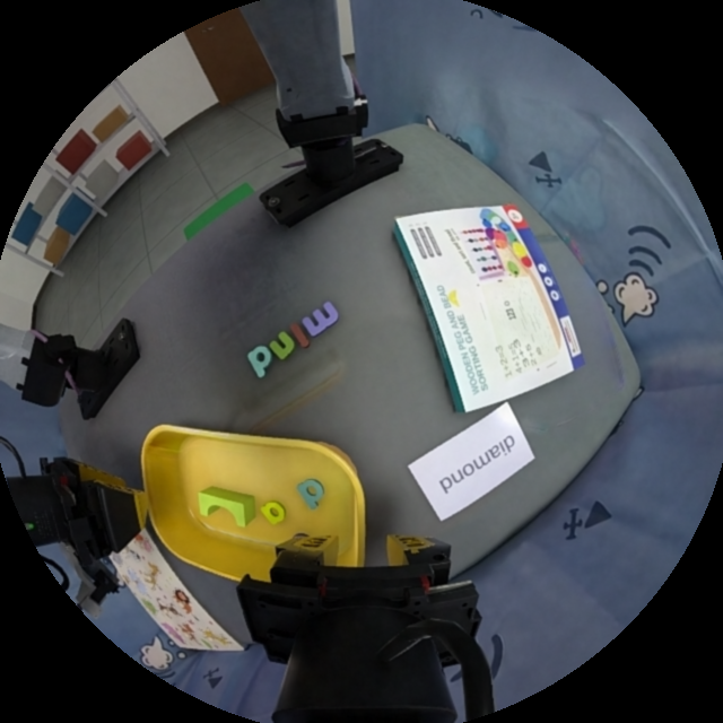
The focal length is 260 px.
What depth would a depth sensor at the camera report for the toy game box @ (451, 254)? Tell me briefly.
The distance from the camera to the toy game box @ (451, 254) is 9.4 in.

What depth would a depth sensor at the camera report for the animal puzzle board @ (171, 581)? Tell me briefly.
The distance from the camera to the animal puzzle board @ (171, 581) is 8.5 in.

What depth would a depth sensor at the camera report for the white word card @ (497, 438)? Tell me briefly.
The distance from the camera to the white word card @ (497, 438) is 9.3 in.

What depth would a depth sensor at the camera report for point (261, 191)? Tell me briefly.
The distance from the camera to point (261, 191) is 12.1 in.

